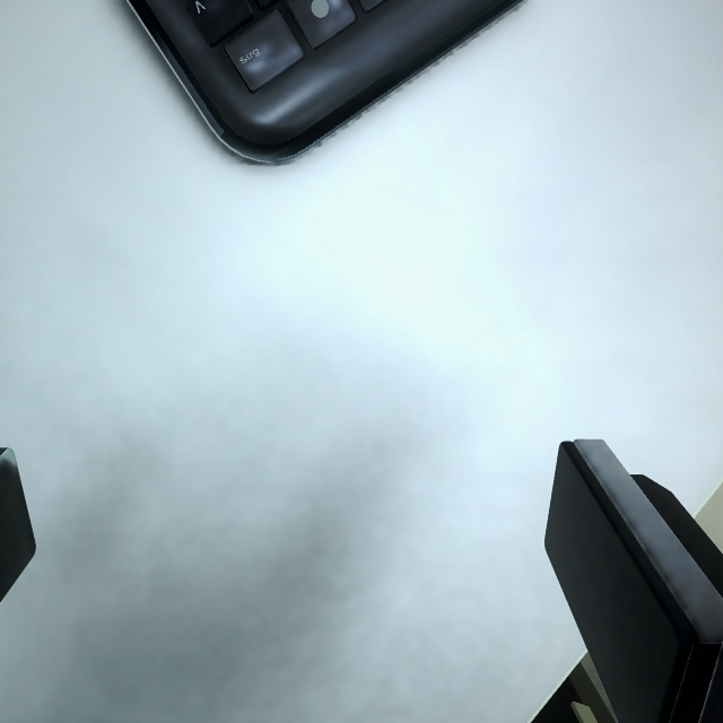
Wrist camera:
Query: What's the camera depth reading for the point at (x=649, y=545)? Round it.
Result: 7 centimeters
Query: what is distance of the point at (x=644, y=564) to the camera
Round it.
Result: 6 centimeters
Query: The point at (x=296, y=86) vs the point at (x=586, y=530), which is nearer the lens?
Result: the point at (x=586, y=530)
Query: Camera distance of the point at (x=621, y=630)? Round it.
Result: 7 centimeters
